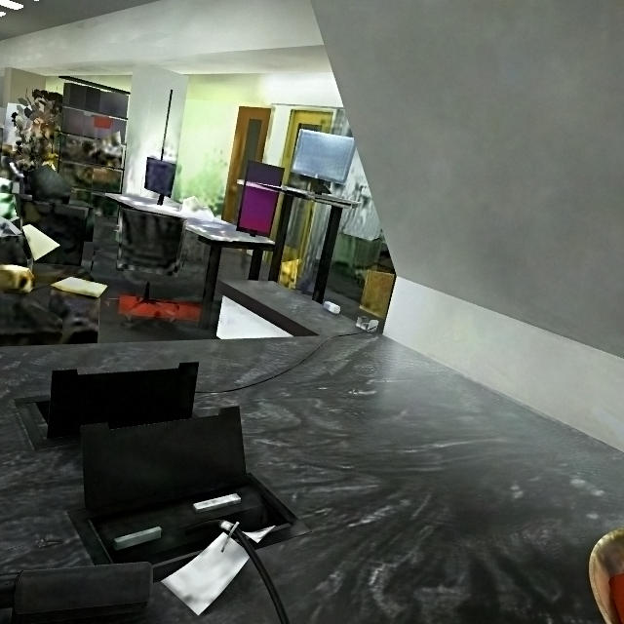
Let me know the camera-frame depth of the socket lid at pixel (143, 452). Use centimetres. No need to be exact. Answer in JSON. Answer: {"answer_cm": 62}
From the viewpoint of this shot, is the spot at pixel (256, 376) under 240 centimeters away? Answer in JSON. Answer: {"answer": true}
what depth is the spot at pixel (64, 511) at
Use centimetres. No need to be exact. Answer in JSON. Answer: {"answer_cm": 56}
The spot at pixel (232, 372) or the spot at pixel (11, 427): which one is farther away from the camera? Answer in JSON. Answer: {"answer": "spot at pixel (232, 372)"}
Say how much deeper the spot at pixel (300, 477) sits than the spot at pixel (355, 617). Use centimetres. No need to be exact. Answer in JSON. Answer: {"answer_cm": 21}
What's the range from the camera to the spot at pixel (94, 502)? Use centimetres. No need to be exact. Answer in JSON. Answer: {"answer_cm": 58}
